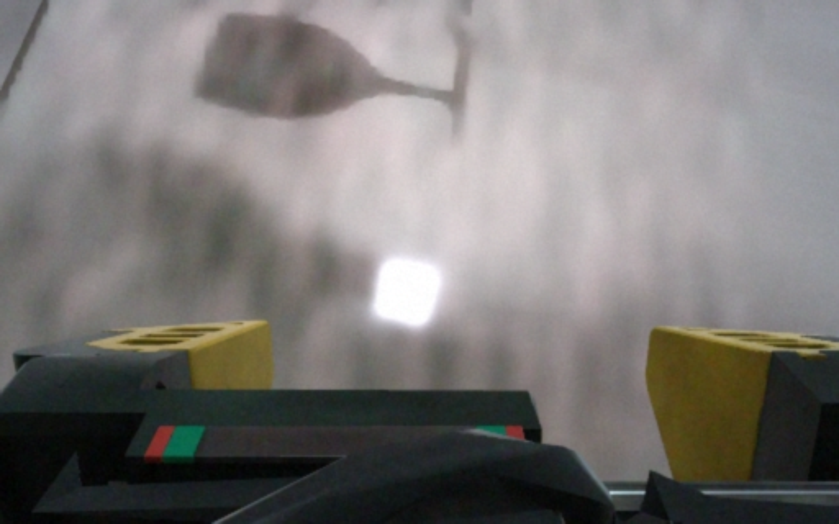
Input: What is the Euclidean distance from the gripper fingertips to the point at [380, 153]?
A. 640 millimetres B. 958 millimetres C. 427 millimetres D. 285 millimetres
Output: C
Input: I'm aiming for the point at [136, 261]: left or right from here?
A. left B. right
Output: A
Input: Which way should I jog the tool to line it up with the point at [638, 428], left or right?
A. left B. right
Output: B
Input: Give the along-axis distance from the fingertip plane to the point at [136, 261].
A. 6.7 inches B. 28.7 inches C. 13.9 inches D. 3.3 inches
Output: C
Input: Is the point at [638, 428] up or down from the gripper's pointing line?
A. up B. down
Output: B
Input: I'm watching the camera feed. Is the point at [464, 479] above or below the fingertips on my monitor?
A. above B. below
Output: B
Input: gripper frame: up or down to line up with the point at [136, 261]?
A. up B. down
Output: B
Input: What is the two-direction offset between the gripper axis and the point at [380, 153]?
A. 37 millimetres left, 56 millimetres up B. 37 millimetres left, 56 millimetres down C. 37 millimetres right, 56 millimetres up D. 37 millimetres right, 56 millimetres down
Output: B
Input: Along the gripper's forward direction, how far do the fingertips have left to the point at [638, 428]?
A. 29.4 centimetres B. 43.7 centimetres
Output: A
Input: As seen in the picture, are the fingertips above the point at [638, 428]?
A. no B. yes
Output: B
